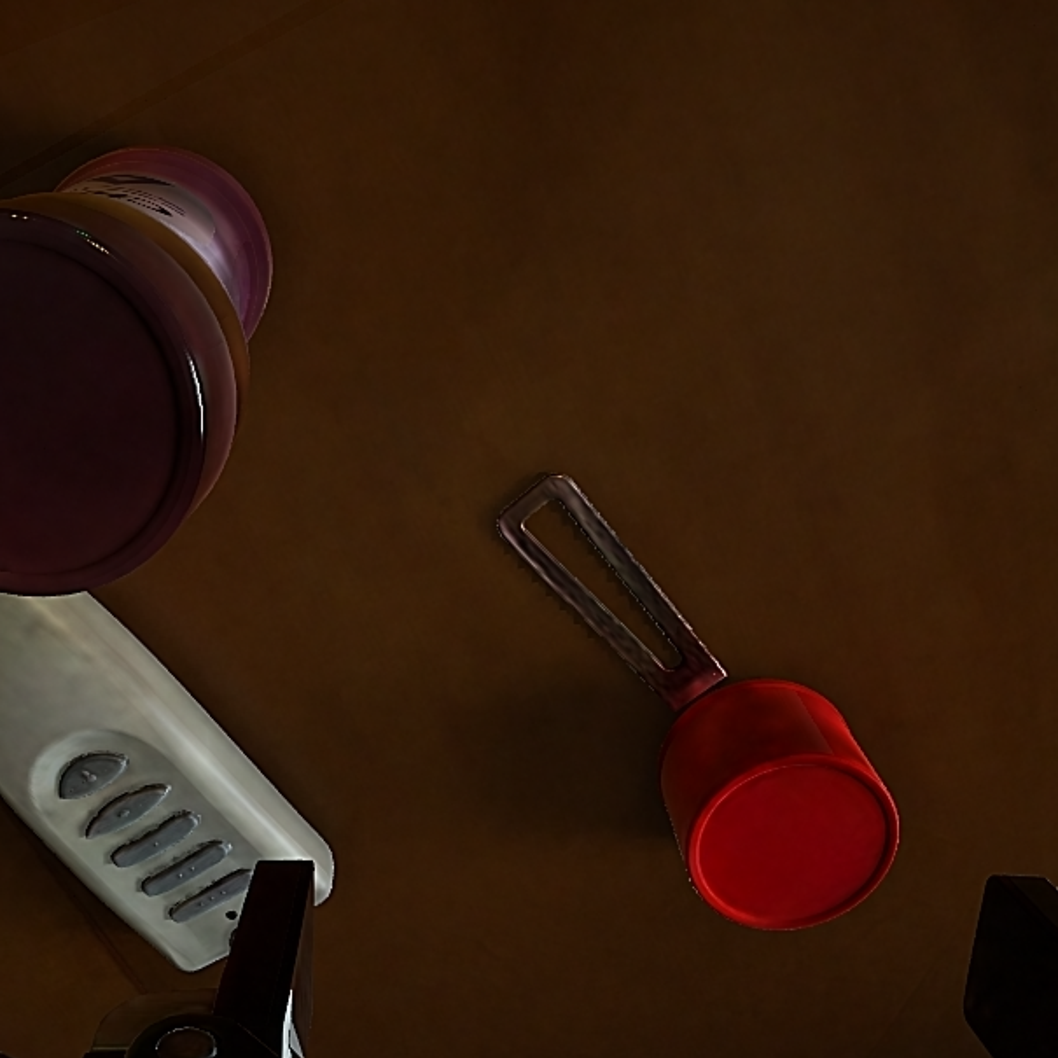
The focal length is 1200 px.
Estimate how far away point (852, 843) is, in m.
0.278
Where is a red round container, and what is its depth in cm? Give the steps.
Position in the image: (763, 807)
Opposite edges: (716, 690), (830, 918)
Apparent size = √((830 − 716)² + (918 − 690)²) = 255 px
Real size ≈ 6.0 cm
Depth = focal length × real size ÷ apparent size = 1200 × 6.0 ÷ 255 = 28.2 cm
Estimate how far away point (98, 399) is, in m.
0.150
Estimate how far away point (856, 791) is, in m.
0.272
